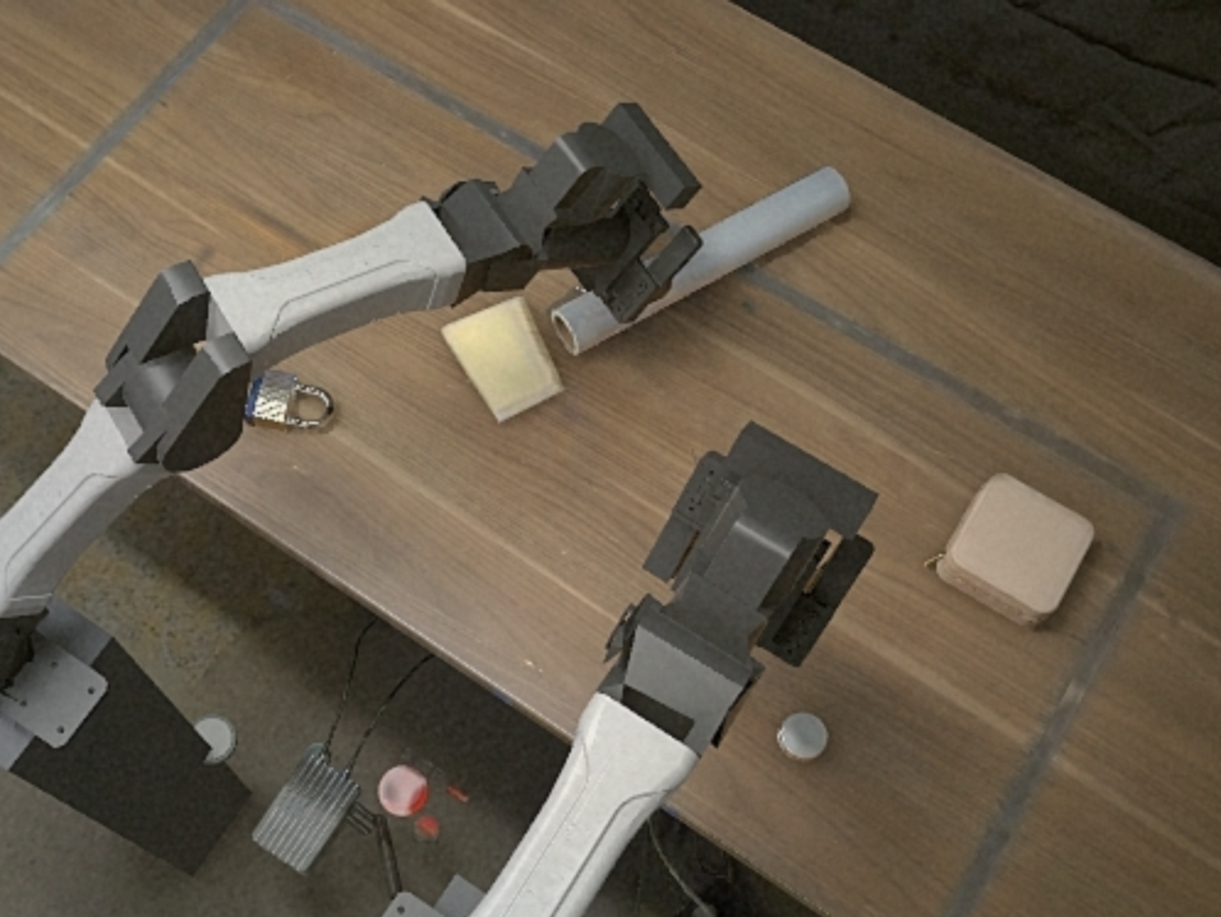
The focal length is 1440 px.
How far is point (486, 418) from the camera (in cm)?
132.8
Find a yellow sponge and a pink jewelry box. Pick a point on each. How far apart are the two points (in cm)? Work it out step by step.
Yellow sponge: pixel (484, 342), depth ≈ 134.0 cm
Pink jewelry box: pixel (1026, 533), depth ≈ 124.5 cm
Gap in the image plane ≈ 49.9 cm
Depth gap = 134.0 − 124.5 = 9.5 cm
Straight-line distance = √(gap in the image plane² + depth gap²) = √(49.9² + 9.5²) = 50.8 cm
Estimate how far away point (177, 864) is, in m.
1.91
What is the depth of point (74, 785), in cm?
138.1
